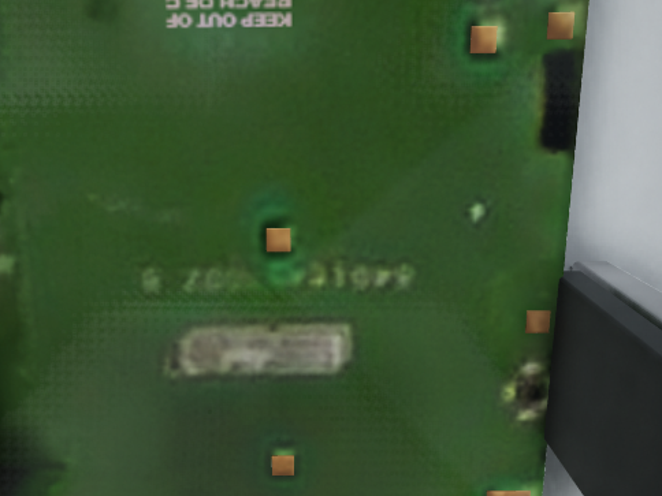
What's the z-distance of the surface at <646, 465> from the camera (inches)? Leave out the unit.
2.5

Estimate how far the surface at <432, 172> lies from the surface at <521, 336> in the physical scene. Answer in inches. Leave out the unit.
0.8

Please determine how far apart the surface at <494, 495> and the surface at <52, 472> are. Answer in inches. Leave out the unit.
2.0

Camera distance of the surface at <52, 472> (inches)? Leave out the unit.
3.3

